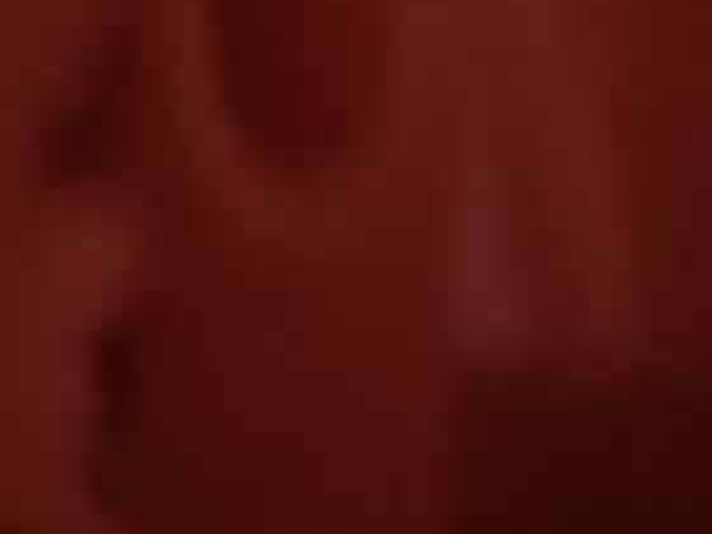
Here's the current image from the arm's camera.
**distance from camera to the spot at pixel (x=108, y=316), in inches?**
The spot at pixel (x=108, y=316) sits about 1.5 inches away.

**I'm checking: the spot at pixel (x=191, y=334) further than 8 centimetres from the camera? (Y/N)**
N

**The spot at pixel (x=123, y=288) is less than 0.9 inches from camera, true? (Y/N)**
N

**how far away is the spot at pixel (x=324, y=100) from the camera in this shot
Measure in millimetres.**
The depth is 36 millimetres.

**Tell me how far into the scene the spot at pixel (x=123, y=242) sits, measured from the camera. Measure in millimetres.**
Maybe 37 millimetres.

